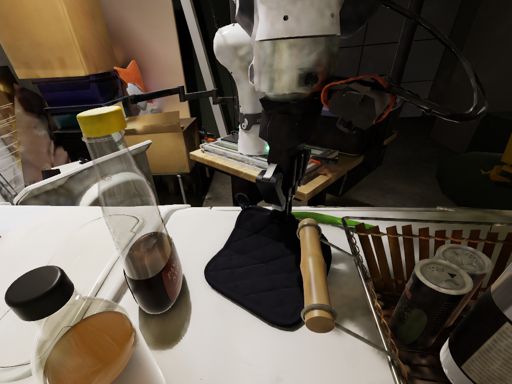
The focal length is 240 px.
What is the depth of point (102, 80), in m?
1.739
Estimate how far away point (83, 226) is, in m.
0.492
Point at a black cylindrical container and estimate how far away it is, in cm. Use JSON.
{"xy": [427, 288], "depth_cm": 21.9}
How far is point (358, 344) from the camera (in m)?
0.274
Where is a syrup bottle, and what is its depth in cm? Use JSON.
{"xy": [118, 202], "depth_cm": 24.1}
